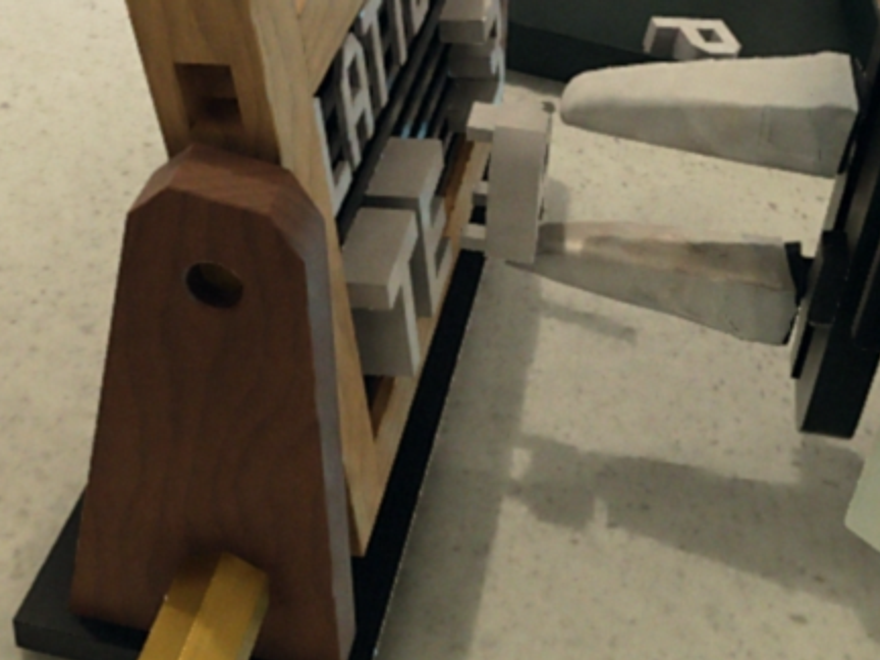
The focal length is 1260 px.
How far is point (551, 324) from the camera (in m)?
0.365
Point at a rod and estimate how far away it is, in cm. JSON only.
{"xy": [223, 599], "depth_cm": 22.6}
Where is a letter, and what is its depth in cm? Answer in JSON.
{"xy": [508, 216], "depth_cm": 27.5}
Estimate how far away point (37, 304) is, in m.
0.320
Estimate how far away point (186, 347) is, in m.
0.197
